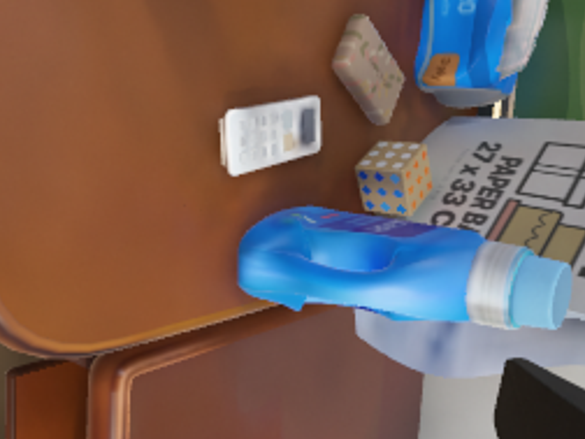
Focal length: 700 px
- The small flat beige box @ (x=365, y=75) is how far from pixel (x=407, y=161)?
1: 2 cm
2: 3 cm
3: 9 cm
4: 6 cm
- 3: 9 cm
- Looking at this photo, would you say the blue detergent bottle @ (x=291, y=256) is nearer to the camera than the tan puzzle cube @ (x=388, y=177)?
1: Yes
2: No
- 1: Yes
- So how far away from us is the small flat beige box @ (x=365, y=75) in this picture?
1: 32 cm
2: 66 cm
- 2: 66 cm
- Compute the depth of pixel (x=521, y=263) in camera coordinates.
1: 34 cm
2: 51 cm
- 2: 51 cm
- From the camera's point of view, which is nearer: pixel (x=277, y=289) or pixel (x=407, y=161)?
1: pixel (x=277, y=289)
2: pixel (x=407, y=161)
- 1: pixel (x=277, y=289)
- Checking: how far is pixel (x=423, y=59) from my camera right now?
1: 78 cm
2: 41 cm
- 1: 78 cm
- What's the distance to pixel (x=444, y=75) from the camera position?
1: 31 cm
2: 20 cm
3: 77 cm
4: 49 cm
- 3: 77 cm
